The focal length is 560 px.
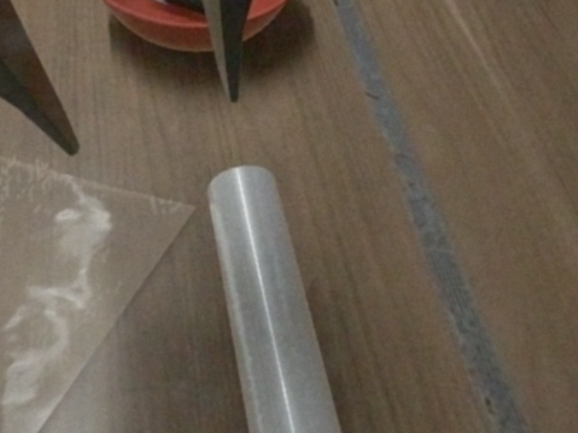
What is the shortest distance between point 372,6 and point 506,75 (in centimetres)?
12.3

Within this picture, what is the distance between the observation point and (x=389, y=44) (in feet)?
1.490

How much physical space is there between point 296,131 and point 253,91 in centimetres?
4.7

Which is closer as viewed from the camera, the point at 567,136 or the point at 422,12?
the point at 567,136

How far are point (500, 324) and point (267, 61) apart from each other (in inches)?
9.63

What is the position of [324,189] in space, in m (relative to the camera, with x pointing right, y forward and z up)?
(0.022, 0.366, 0.018)

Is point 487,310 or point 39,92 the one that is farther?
point 487,310

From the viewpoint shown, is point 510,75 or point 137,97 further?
point 510,75

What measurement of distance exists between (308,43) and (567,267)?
243 millimetres

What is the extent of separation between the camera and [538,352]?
0.325 meters

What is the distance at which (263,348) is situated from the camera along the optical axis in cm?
26.1

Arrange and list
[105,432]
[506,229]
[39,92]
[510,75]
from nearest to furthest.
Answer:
1. [39,92]
2. [105,432]
3. [506,229]
4. [510,75]

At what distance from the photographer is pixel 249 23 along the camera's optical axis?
375 millimetres

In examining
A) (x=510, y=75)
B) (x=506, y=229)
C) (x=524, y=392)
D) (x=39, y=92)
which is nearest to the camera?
(x=39, y=92)

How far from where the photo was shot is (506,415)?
0.303 m

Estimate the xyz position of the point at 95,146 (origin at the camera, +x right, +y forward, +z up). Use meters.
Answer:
(-0.129, 0.359, 0.047)

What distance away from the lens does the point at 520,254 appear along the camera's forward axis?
36.0 cm

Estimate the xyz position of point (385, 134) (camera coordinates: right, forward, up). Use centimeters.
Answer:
(6.7, 40.0, 5.9)

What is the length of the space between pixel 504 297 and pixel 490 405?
66mm

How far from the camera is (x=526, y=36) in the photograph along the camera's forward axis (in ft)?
1.579

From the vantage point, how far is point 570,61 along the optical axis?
1.541 ft

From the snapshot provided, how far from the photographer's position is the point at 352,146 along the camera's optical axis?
0.389m

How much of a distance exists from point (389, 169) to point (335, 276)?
9.3 centimetres
